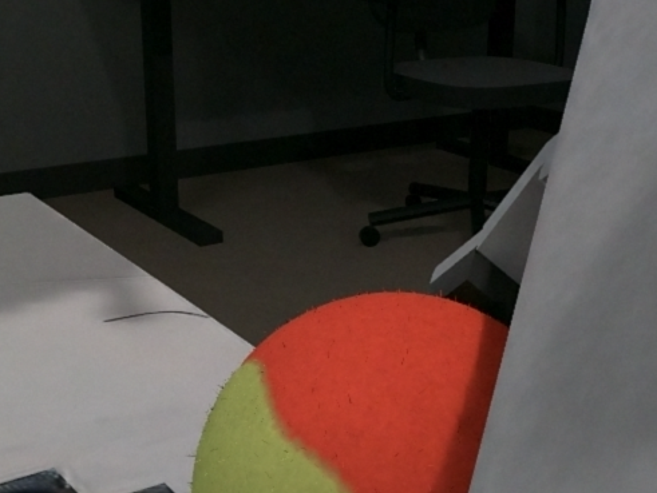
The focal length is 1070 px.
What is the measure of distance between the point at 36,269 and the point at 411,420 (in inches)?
16.13

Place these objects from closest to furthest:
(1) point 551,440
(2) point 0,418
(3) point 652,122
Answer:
(1) point 551,440
(3) point 652,122
(2) point 0,418

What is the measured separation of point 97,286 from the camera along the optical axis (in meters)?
0.51

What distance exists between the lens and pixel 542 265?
0.14 metres

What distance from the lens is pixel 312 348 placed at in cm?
16.3

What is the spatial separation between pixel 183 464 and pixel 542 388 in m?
0.25

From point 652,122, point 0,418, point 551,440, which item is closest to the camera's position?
point 551,440

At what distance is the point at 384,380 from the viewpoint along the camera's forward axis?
0.506ft

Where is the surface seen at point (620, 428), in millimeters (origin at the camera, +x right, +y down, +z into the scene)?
(27, 17, 97)

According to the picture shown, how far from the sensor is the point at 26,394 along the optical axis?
0.40 m

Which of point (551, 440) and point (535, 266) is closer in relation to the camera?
point (551, 440)

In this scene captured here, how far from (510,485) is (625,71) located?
0.256 ft

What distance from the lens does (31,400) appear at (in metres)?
0.40

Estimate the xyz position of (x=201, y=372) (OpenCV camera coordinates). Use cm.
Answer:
(-4.9, 4.9, 41.8)

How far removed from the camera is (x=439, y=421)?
151 millimetres

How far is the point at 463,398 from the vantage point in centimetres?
15.3

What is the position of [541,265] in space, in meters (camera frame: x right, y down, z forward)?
(0.027, 0.002, 0.137)

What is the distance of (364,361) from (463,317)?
0.067 feet

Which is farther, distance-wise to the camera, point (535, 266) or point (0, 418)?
point (0, 418)

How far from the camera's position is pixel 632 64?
15.9cm

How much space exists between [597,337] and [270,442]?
59 millimetres

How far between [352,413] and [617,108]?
0.190 ft
